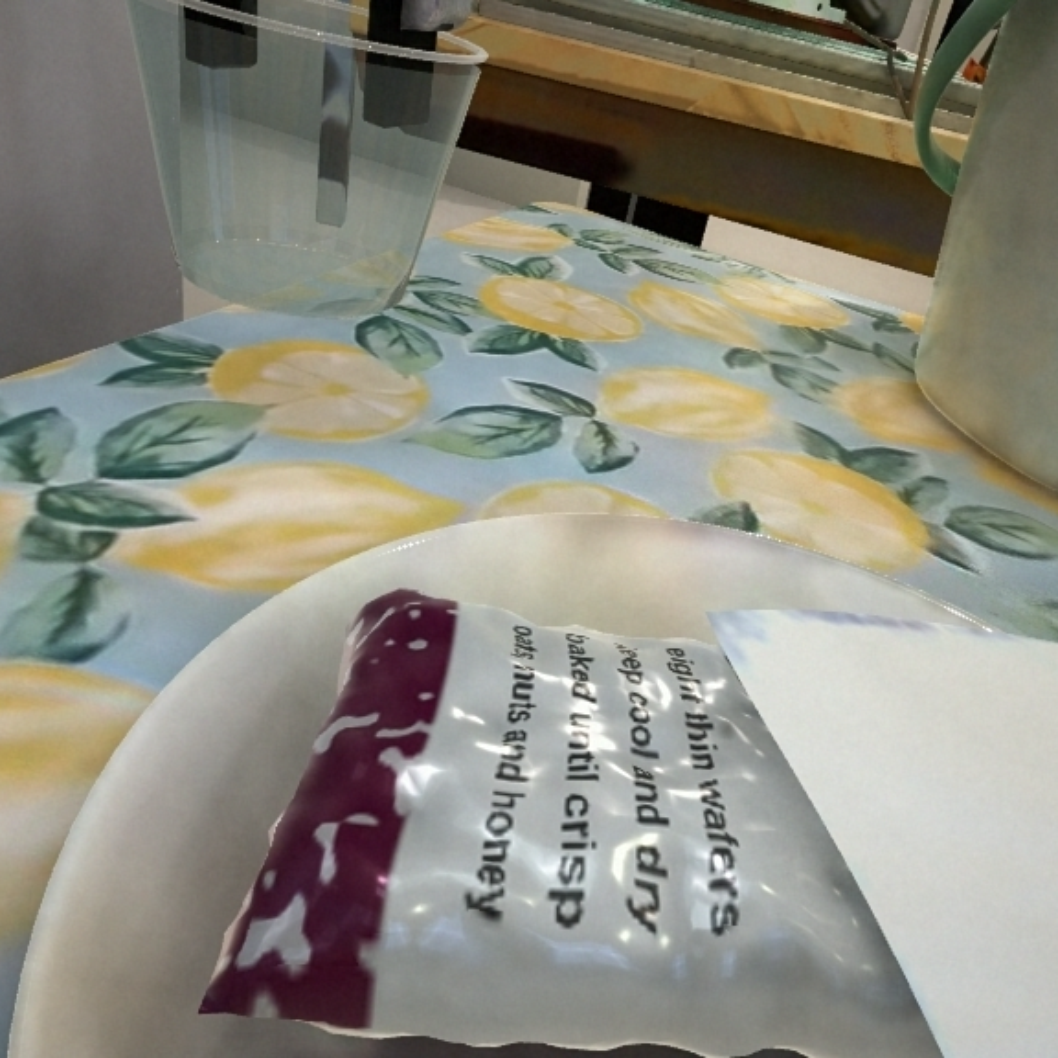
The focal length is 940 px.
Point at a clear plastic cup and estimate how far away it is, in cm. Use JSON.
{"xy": [316, 138], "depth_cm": 24.1}
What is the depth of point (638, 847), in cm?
12.3
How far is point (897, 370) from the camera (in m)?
0.48
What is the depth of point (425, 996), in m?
0.11
